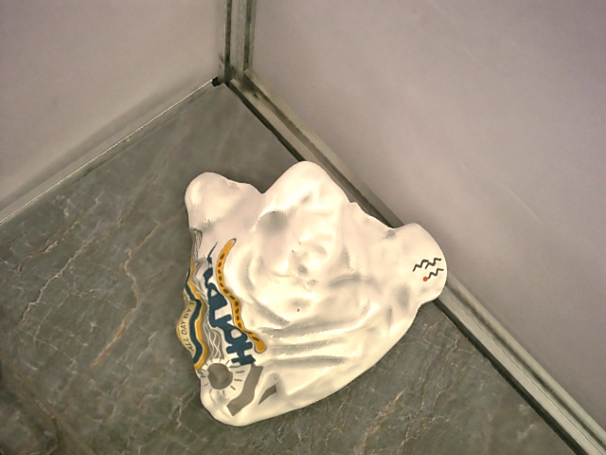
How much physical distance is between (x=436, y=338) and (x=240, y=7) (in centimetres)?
37.4

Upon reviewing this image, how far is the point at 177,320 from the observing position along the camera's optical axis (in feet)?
4.333

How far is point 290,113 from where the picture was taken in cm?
146.9

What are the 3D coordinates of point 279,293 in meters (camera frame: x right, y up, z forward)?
(-0.020, -0.058, 1.234)

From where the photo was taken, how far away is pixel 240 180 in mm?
1392

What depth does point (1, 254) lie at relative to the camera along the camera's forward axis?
134.0cm

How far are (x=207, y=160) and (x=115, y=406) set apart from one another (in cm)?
27.0

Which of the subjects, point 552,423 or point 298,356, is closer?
point 298,356

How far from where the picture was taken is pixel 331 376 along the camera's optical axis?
4.154ft

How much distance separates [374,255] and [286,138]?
0.194 m

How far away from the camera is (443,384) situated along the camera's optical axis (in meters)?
1.309

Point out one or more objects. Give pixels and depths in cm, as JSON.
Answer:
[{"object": "white printed cloth", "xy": [251, 308], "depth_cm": 123.9}]

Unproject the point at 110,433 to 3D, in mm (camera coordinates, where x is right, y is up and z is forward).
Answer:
(-174, -186, 1267)

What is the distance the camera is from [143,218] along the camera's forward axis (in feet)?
4.484

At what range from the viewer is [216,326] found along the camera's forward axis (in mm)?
1249

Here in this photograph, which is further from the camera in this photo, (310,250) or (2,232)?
(2,232)

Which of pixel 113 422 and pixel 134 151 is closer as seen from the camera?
pixel 113 422

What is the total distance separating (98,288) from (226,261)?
15.6 centimetres
